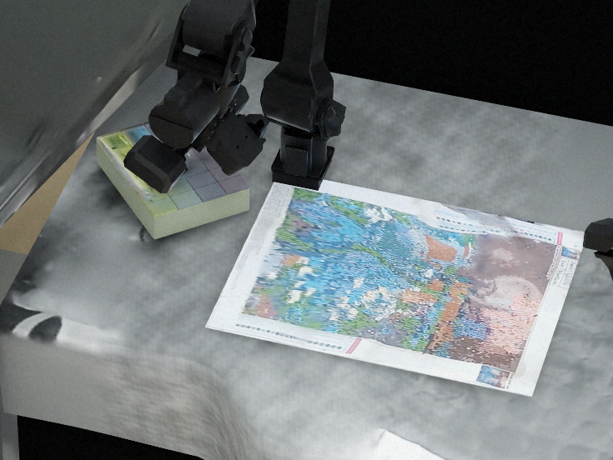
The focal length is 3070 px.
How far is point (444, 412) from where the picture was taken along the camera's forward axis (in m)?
3.47

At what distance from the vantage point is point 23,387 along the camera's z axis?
3.64m

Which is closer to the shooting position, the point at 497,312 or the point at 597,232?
the point at 597,232

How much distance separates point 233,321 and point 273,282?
0.08 metres

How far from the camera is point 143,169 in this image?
3442mm

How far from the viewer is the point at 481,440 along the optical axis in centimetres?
343.8

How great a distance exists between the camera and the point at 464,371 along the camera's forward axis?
137.85 inches

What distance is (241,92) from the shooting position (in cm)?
354.3

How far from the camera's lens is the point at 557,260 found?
365.4cm

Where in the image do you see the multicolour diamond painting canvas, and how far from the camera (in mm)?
(386,279), 3620 mm

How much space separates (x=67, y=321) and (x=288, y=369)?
27.0 cm

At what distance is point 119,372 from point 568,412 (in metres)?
0.52

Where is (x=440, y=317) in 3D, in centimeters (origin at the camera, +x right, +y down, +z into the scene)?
(15.6, 10.2, 357.0)

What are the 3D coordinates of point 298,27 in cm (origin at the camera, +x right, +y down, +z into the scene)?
(-0.9, -23.8, 361.2)

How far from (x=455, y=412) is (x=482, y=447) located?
0.06 metres

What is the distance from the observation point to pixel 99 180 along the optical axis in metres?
3.76
